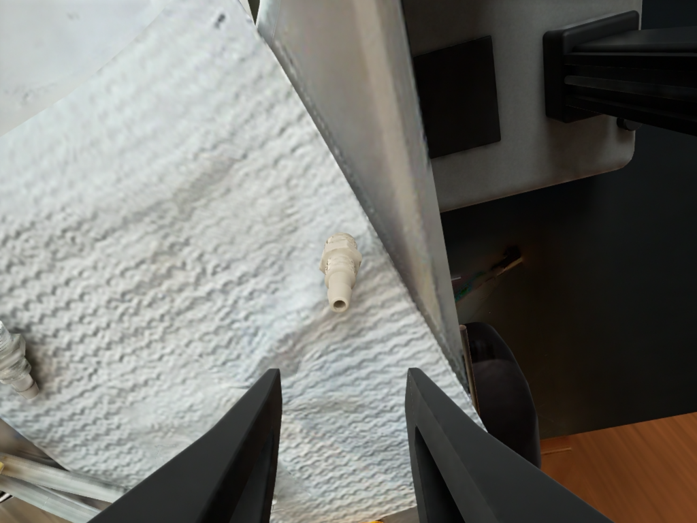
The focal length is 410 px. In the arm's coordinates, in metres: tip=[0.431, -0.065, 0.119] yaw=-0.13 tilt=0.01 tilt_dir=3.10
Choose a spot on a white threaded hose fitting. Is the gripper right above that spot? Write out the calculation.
White threaded hose fitting: at (339, 285)
Where the gripper would land: (344, 272)
Offset right in the image: about -0.002 m
Offset up in the image: about 0.015 m (as if seen from straight overhead; perspective puts the point's pixel below the landing spot)
Image right, in the arm's axes = (cos(yaw), sin(yaw)) = (cos(-0.13), sin(-0.13)) = (0.992, -0.130)
Image up, in the arm's axes = (-sin(yaw), cos(yaw)) = (0.130, 0.992)
Move = offset right * image right + offset up * image up = -0.002 * (0.992, -0.130) + 0.015 * (0.130, 0.992) = (0.000, 0.015) m
New position = tip + move = (0.431, -0.065) + (0.000, 0.015) = (0.431, -0.050) m
Length of the move = sqrt(0.000^2 + 0.015^2) = 0.015 m
Lined up (within 0.02 m)? 0.015 < 0.02, so yes
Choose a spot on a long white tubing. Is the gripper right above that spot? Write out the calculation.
Long white tubing: at (102, 489)
Where the gripper would land: (344, 272)
Offset right in the image: about -0.132 m
Offset up in the image: about -0.136 m
Image right, in the arm's axes = (cos(yaw), sin(yaw)) = (cos(-0.13), sin(-0.13)) = (0.992, -0.130)
Image up, in the arm's axes = (-sin(yaw), cos(yaw)) = (0.130, 0.992)
Move = offset right * image right + offset up * image up = -0.132 * (0.992, -0.130) + (-0.136) * (0.130, 0.992) = (-0.149, -0.118) m
New position = tip + move = (0.431, -0.065) + (-0.149, -0.118) = (0.282, -0.183) m
Length of the move = sqrt((-0.149)^2 + (-0.118)^2) = 0.190 m
Lined up (within 0.02 m)? 0.190 >= 0.02, so no
